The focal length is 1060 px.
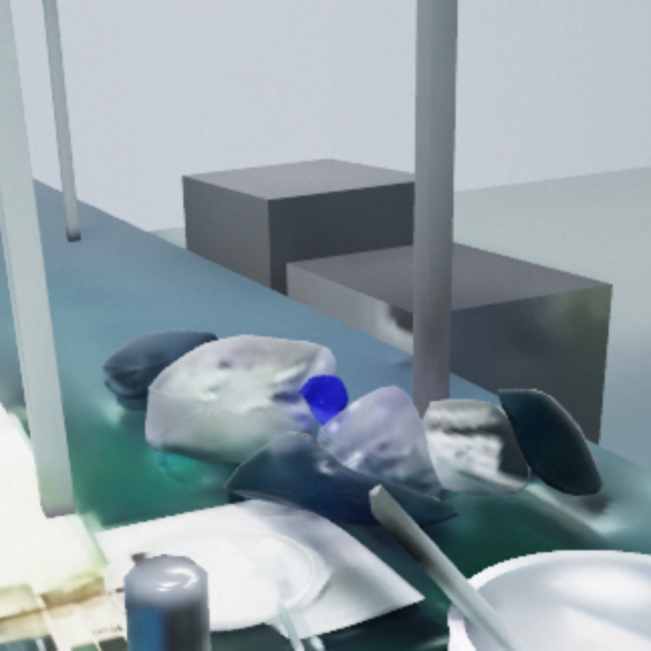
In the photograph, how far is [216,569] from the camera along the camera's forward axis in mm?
1180

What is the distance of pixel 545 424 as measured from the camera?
4.549 feet

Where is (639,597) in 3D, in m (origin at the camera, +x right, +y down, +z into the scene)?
(0.226, 0.200, 0.795)

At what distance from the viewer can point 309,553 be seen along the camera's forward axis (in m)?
1.209

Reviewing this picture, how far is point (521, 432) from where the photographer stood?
138.4cm

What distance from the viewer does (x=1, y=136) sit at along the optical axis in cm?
120.0

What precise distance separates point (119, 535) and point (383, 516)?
26.99 inches

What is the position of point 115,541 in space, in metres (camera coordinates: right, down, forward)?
(-0.256, 0.265, 1.257)

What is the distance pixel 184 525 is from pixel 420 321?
437 millimetres

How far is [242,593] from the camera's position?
3.689ft

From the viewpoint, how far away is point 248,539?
1254 mm

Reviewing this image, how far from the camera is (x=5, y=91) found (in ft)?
3.912

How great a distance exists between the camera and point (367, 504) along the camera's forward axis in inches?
50.29

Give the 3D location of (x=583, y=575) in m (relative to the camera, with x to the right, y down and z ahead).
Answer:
(0.187, 0.186, 0.798)
